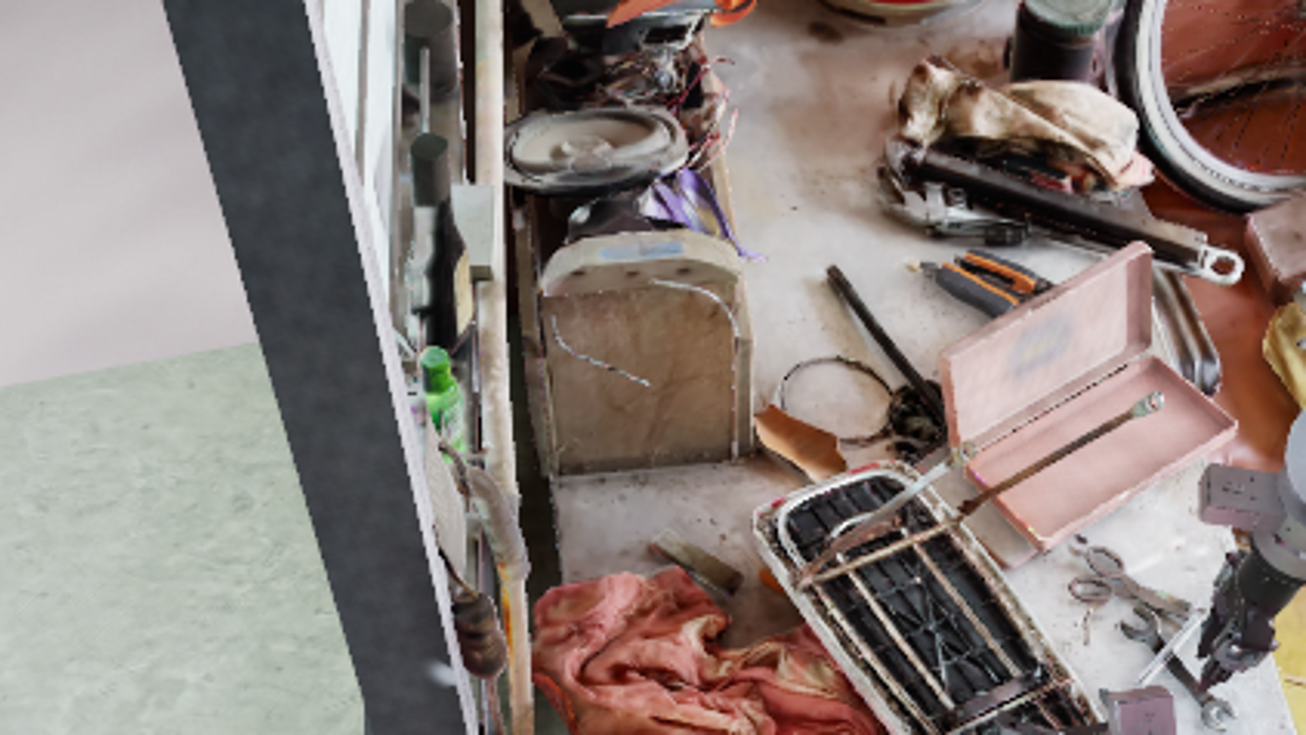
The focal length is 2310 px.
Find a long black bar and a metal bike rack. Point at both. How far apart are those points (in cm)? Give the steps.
Long black bar: pixel (952, 174), depth ≈ 232.0 cm
Metal bike rack: pixel (949, 656), depth ≈ 195.3 cm
Offset in the image plane ≈ 46.4 cm
Depth offset = 232.0 - 195.3 = 36.7 cm
Total distance = √(offset in the image plane² + depth offset²) = √(46.4² + 36.7²) = 59.2 cm
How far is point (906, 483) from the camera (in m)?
2.049
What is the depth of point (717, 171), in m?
2.131
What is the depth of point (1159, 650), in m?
2.024
